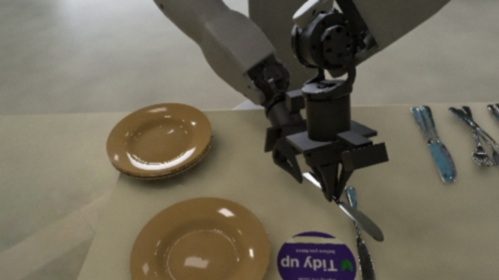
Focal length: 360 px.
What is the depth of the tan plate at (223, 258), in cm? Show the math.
Real size ≈ 22.2 cm
Edges: (130, 258), (270, 258)
Size in the image = 270 − 130 = 140 px
Depth = focal length × real size / size in the image = 360 × 22.2 / 140 = 57.1 cm
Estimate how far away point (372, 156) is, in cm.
40.6
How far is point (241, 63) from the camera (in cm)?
67.1
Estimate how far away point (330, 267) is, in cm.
56.3
